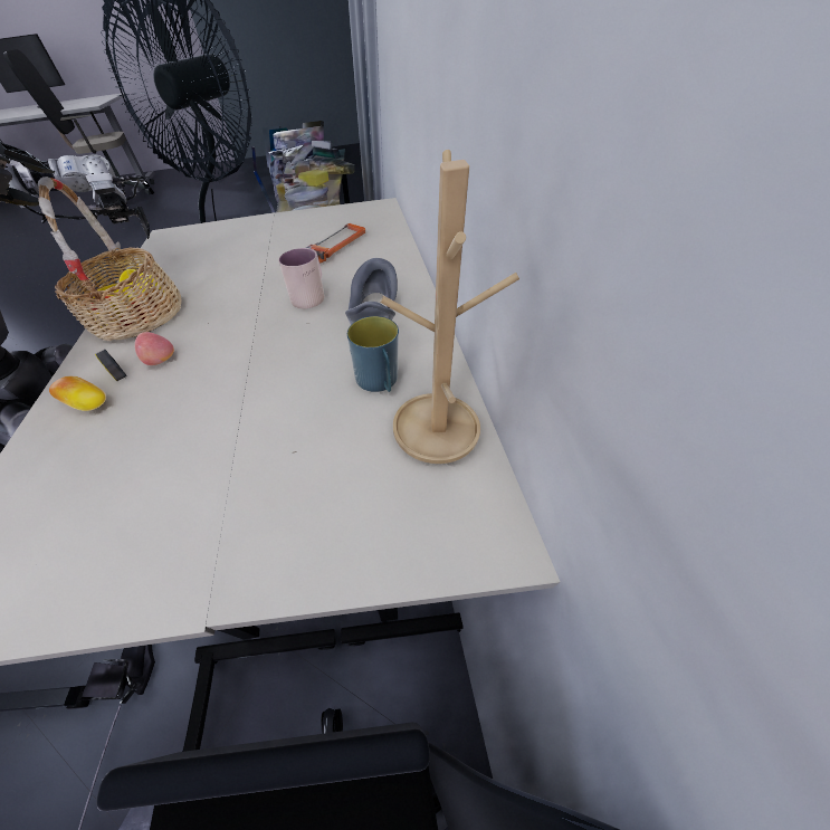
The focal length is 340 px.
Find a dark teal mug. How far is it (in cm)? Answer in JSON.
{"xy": [377, 366], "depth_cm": 53.2}
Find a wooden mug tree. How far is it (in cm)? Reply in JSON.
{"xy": [442, 433], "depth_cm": 50.2}
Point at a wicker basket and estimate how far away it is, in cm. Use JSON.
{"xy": [102, 333], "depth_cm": 71.0}
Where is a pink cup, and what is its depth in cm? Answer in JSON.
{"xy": [296, 274], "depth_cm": 68.9}
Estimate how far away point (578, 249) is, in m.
0.277
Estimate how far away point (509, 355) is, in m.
0.428
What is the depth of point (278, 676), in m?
0.987
